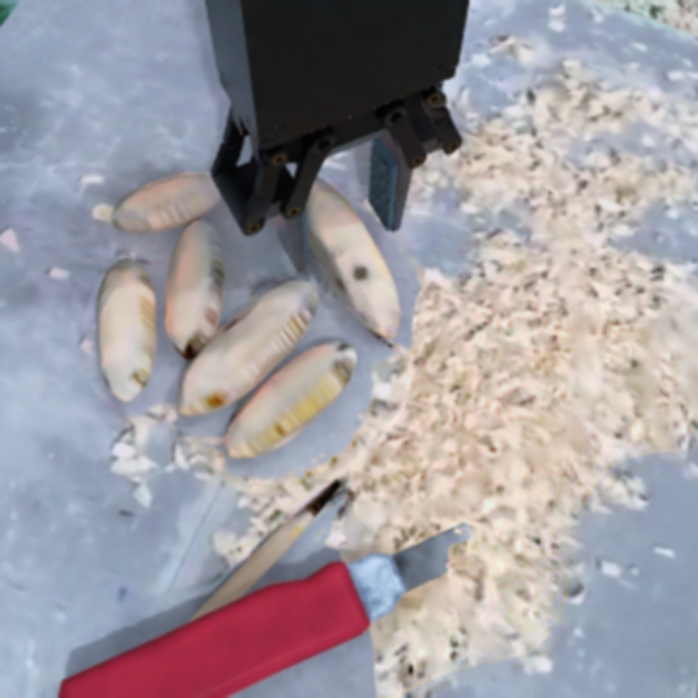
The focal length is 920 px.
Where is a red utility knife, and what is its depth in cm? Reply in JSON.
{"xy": [291, 634], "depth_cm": 40.5}
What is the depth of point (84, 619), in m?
0.419
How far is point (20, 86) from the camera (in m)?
0.535
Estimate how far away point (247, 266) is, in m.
0.504
